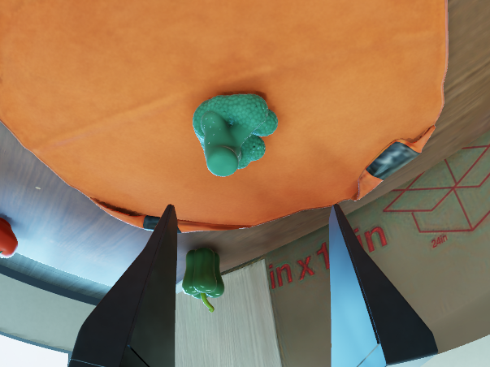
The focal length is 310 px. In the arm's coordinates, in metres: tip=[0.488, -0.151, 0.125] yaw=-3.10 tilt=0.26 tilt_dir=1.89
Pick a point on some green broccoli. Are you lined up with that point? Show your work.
Green broccoli: at (235, 144)
Going straight down, the gripper lands at: (246, 133)
Offset right in the picture ≈ -0.007 m
Offset up in the picture ≈ 0.007 m (measured in the arm's xy plane; from this camera angle, the point appears below the landing spot)
Picture right, in the arm's axes = (cos(yaw), sin(yaw)) = (cos(-3.10), sin(-3.10)) = (-0.999, -0.042)
Picture up, in the arm's axes = (-sin(yaw), cos(yaw)) = (0.042, -0.999)
Move = offset right * picture right + offset up * picture up = -0.007 * (-0.999, -0.042) + 0.007 * (0.042, -0.999) = (0.007, -0.007) m
Target = tip + move = (0.488, -0.151) + (0.007, -0.007) = (0.495, -0.158) m
Length of the move = sqrt(0.007^2 + (-0.007)^2) = 0.010 m
Lined up (within 0.02 m)? 0.010 < 0.02, so yes
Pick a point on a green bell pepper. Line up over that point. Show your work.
Green bell pepper: at (204, 267)
Going straight down, the gripper lands at: (246, 133)
Offset right in the picture ≈ -0.050 m
Offset up in the picture ≈ -0.194 m
Picture right, in the arm's axes = (cos(yaw), sin(yaw)) = (cos(-3.10), sin(-3.10)) = (-0.999, -0.042)
Picture up, in the arm's axes = (-sin(yaw), cos(yaw)) = (0.042, -0.999)
Move = offset right * picture right + offset up * picture up = -0.050 * (-0.999, -0.042) + (-0.194) * (0.042, -0.999) = (0.042, 0.196) m
Target = tip + move = (0.488, -0.151) + (0.042, 0.196) = (0.530, 0.045) m
Length of the move = sqrt(0.042^2 + 0.196^2) = 0.200 m
Lined up already (within 0.02 m)? 0.200 >= 0.02, so no
